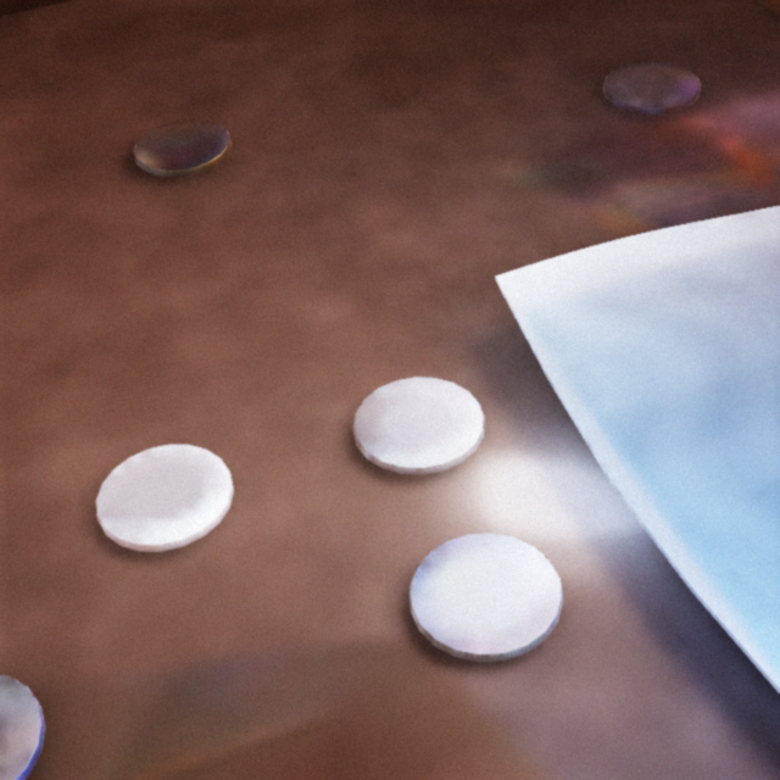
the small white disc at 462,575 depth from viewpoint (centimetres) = 19.3
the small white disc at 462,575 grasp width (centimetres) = 2.5
